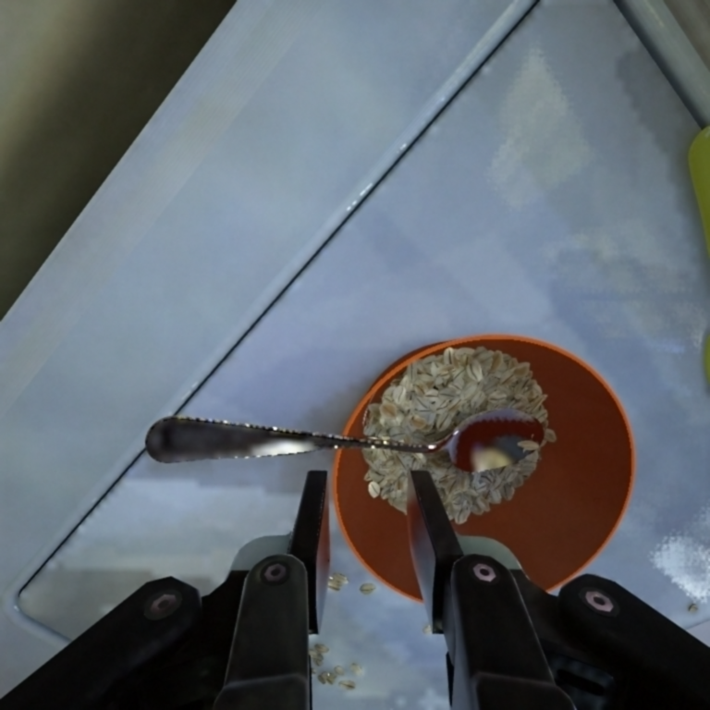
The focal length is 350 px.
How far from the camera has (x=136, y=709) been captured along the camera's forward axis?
0.07 meters

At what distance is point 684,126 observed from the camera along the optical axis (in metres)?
0.16

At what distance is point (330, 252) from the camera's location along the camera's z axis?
167 mm

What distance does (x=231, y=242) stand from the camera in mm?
163

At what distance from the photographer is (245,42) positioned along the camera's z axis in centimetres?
14.4

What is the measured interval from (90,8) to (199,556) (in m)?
0.28

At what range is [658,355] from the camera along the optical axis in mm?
181

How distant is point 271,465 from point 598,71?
0.24 m

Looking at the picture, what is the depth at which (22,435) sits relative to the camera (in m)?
0.18

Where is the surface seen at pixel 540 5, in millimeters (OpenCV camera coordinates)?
(78, -146, 147)

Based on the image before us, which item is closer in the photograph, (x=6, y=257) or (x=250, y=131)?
(x=250, y=131)

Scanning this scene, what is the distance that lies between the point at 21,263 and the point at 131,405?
0.501 feet

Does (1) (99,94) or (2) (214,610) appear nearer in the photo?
(2) (214,610)

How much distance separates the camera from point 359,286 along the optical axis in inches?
6.68

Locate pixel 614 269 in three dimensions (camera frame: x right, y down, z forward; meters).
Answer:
(0.126, -0.042, 0.171)

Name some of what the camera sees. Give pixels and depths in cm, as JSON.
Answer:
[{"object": "metal spoon", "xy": [175, 441], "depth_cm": 10.4}, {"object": "rolled oats", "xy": [403, 394], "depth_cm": 15.5}]

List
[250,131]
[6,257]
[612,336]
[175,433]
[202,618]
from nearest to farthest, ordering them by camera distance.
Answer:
[202,618]
[175,433]
[250,131]
[612,336]
[6,257]

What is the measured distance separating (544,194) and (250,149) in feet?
0.44
